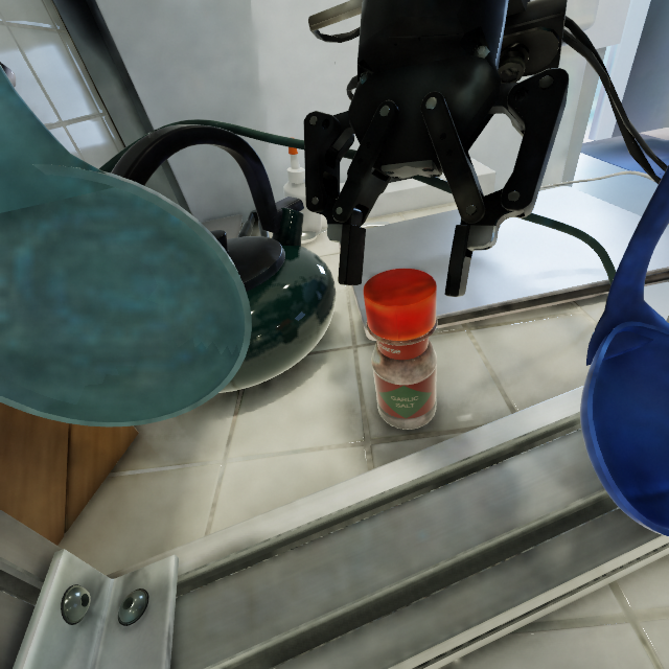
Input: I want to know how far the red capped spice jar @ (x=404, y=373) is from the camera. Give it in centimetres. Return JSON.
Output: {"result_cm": 22.2}
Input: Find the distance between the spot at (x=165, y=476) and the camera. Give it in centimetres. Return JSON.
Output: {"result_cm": 26.5}
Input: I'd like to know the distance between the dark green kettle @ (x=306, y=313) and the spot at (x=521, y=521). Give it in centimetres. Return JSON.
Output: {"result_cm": 20.2}
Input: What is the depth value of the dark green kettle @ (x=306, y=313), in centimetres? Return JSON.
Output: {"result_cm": 29.3}
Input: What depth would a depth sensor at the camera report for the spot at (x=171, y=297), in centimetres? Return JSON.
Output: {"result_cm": 11.1}
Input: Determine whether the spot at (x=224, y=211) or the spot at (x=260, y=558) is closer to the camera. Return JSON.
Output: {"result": "spot at (x=260, y=558)"}
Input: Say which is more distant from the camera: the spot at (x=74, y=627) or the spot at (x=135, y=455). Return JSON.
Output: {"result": "spot at (x=135, y=455)"}
